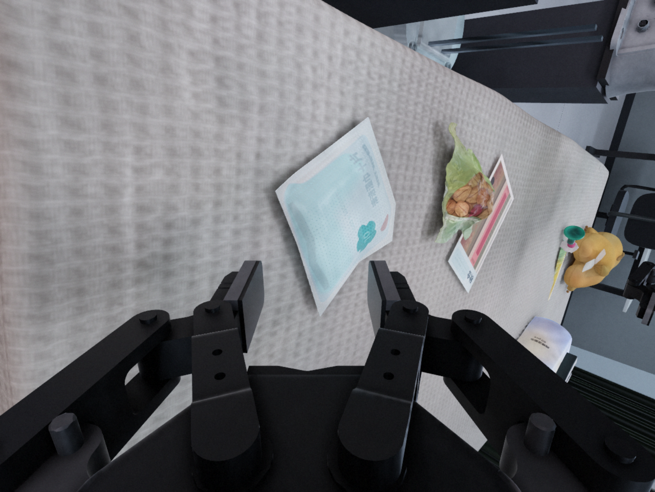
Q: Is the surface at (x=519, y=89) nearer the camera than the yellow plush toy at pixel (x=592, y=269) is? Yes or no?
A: yes
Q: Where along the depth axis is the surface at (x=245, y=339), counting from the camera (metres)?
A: 0.133 m
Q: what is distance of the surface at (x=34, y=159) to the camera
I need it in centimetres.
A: 12.9 cm
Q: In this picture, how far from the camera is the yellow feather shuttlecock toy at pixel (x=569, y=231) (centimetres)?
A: 74.2 cm
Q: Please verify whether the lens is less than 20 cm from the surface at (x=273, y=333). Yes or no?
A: no
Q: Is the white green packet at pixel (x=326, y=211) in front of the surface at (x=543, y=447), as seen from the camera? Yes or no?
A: no
